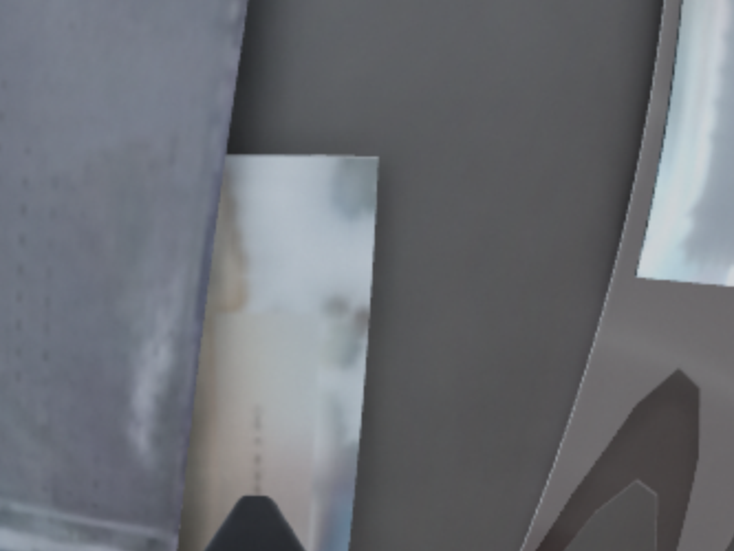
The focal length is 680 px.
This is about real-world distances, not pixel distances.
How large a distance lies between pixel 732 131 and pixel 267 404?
0.268 ft

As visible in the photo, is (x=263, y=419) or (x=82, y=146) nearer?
(x=82, y=146)

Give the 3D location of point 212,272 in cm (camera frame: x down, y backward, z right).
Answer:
(0.0, -9.1, -2.1)

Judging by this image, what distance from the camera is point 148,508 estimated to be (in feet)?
0.317

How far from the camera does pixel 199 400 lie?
97mm

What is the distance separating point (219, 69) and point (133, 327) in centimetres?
3.6

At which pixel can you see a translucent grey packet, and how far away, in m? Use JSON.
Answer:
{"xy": [20, 380], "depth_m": 0.087}

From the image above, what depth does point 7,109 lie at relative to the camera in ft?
0.248

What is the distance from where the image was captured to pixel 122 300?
0.282 feet

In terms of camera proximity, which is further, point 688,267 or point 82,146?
point 688,267

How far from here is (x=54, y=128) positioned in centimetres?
7.8

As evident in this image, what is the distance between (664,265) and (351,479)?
0.195 ft

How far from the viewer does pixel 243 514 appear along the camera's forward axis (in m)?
0.080

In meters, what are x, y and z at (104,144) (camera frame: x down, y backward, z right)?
(-0.017, -0.079, -0.033)

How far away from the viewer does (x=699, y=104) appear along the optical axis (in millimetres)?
90

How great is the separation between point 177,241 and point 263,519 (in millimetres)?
37

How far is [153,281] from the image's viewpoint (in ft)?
0.282
